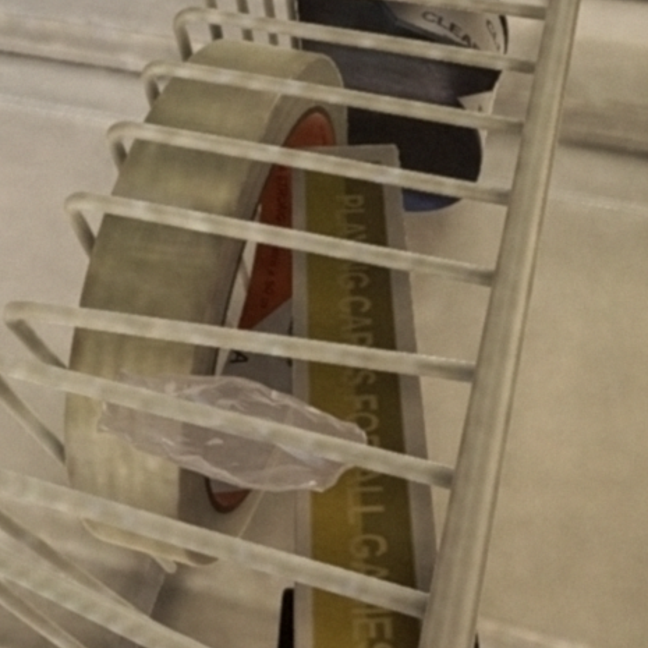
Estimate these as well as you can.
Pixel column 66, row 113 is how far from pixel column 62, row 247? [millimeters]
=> approximately 64 mm
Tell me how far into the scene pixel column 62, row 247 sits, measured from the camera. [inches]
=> approximately 10 in
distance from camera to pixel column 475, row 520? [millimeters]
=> approximately 79 mm
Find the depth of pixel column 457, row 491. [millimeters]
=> approximately 81 mm
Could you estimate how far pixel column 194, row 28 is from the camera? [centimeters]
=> approximately 31 cm
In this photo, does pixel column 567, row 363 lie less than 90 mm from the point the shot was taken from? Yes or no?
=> no
